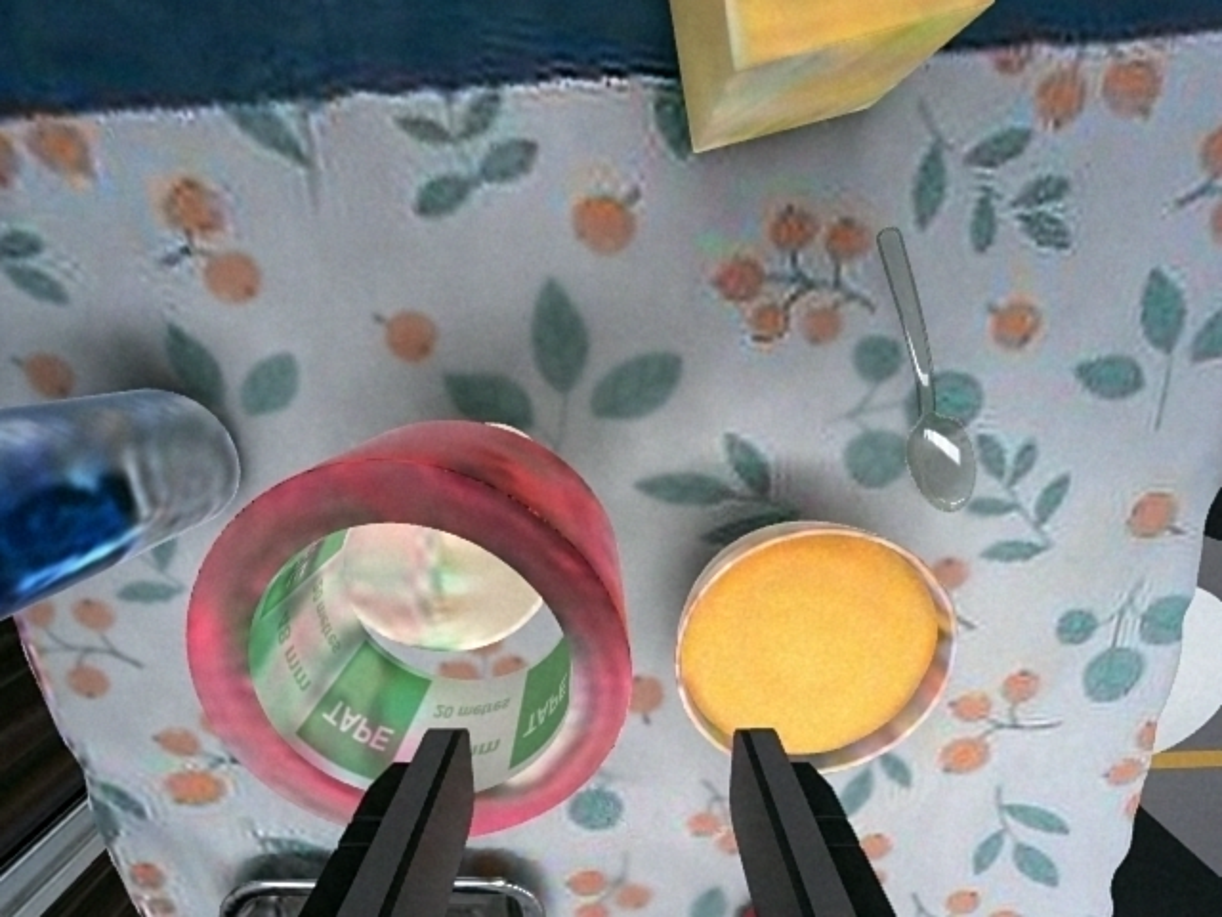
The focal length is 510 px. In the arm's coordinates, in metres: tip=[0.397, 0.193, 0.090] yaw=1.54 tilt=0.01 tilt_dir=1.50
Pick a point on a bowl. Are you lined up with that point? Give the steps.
Bowl: at (760, 539)
Going straight down, the gripper lands at: (602, 672)
Gap right in the image ~ 0.062 m
Gap up in the image ~ 0.000 m
Image right, in the arm's axes = (cos(yaw), sin(yaw)) = (cos(1.54), sin(1.54)) = (0.031, 1.000)
Image up, in the arm's axes = (-sin(yaw), cos(yaw)) = (-1.000, 0.031)
Move = gap right * image right + gap up * image up = 0.062 * (0.031, 1.000) + 0.000 * (-1.000, 0.031) = (0.002, 0.062) m
Goal = tip + move = (0.397, 0.193) + (0.002, 0.062) = (0.399, 0.255) m
Distance to move = sqrt(0.002**2 + 0.062**2) = 0.062 m
Lined up (within 0.02 m)? 0.062 >= 0.02, so no
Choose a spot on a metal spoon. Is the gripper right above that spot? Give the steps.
Metal spoon: at (946, 467)
Going straight down, the gripper lands at: (602, 672)
Gap right in the image ~ 0.163 m
Gap up in the image ~ 0.017 m
Image right, in the arm's axes = (cos(yaw), sin(yaw)) = (cos(1.54), sin(1.54)) = (0.031, 1.000)
Image up, in the arm's axes = (-sin(yaw), cos(yaw)) = (-1.000, 0.031)
Move = gap right * image right + gap up * image up = 0.163 * (0.031, 1.000) + 0.017 * (-1.000, 0.031) = (-0.012, 0.164) m
Goal = tip + move = (0.397, 0.193) + (-0.012, 0.164) = (0.385, 0.357) m
Distance to move = sqrt((-0.012)**2 + 0.164**2) = 0.164 m
Lined up (within 0.02 m)? 0.164 >= 0.02, so no
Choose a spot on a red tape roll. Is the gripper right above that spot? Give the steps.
Red tape roll: at (243, 627)
Going straight down, the gripper lands at: (602, 672)
Gap right in the image ~ -0.084 m
Gap up in the image ~ 0.013 m
Image right, in the arm's axes = (cos(yaw), sin(yaw)) = (cos(1.54), sin(1.54)) = (0.031, 1.000)
Image up, in the arm's axes = (-sin(yaw), cos(yaw)) = (-1.000, 0.031)
Move = gap right * image right + gap up * image up = -0.084 * (0.031, 1.000) + 0.013 * (-1.000, 0.031) = (-0.016, -0.084) m
Goal = tip + move = (0.397, 0.193) + (-0.016, -0.084) = (0.381, 0.109) m
Distance to move = sqrt((-0.016)**2 + (-0.084)**2) = 0.086 m
Lined up (within 0.02 m)? 0.086 >= 0.02, so no
